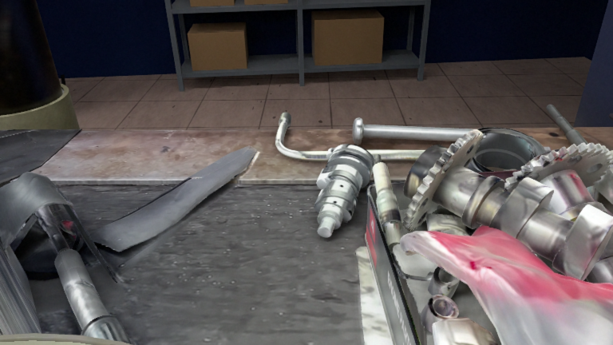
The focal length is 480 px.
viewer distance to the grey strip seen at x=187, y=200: 38 cm
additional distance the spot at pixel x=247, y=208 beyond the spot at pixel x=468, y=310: 13 cm
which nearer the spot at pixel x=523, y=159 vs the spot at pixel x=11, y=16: the spot at pixel x=523, y=159
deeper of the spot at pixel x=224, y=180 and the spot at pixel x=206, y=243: the spot at pixel x=224, y=180
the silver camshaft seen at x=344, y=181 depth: 35 cm
